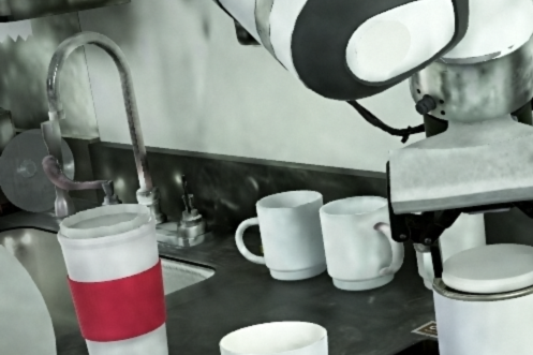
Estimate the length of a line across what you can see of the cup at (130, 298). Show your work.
Real span ~ 8.1 cm
Endpoints: (74, 305), (163, 294)
Apparent span = sqrt((163 - 74)**2 + (305 - 294)**2) = 90 px
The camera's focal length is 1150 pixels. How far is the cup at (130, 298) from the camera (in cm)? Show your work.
Depth = focal length * real span / apparent span = 1150 * 8.1 / 90 = 103.5 cm
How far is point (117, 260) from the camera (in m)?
1.014
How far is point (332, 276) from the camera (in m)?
1.284
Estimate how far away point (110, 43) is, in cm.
155.4
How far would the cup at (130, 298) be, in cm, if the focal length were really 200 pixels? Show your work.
Depth = focal length * real span / apparent span = 200 * 8.1 / 90 = 18.0 cm
